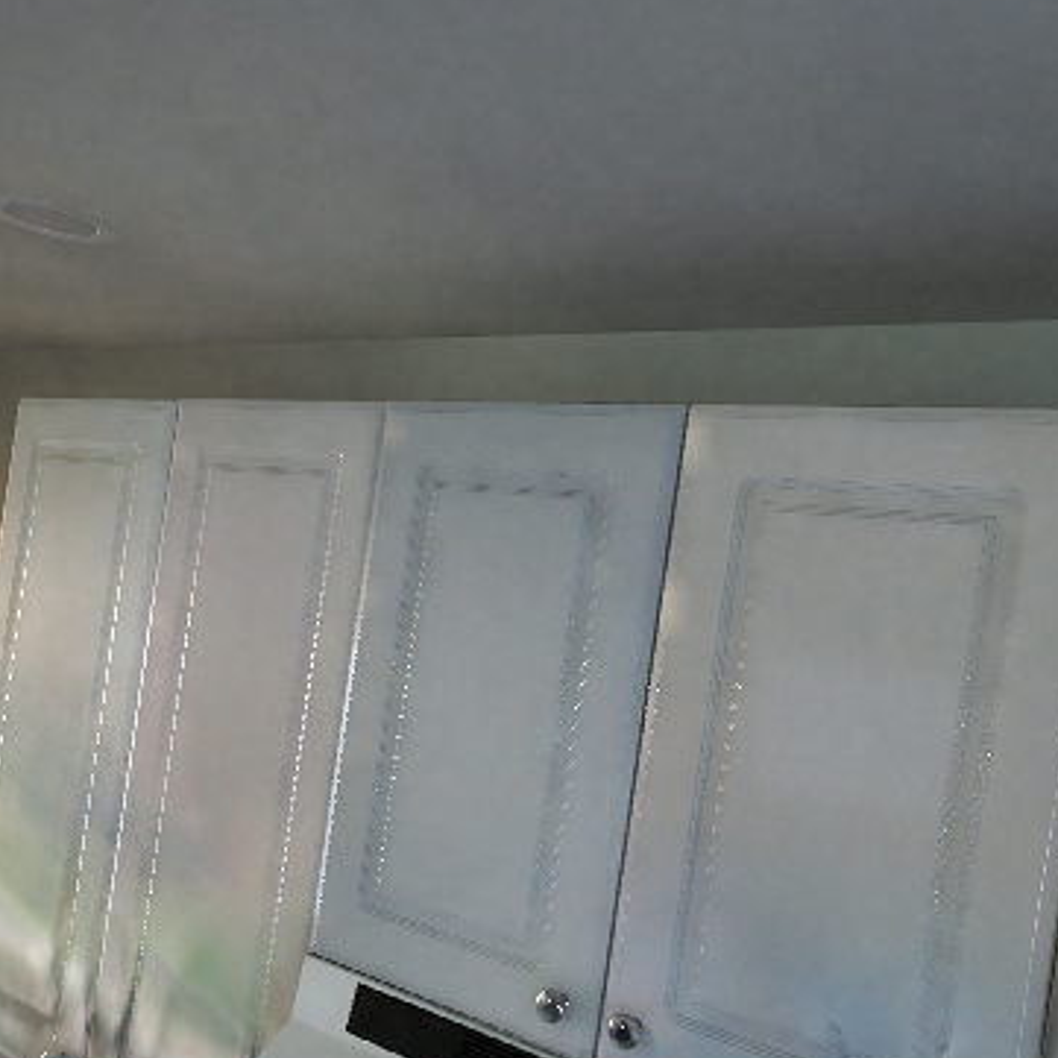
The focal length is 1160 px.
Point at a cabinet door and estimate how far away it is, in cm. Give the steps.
Position in the image: (80, 529)
Opposite edges: (6, 1057), (100, 398)
Size in the image = √((100 − 6)² + (1057 − 398)²) = 666 px
Physical size ≈ 90.2 cm
Depth = focal length × physical size ÷ size in the image = 1160 × 90.2 ÷ 666 = 157.1 cm
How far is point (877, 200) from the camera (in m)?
0.952
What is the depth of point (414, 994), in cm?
116.7
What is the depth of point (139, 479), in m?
1.504
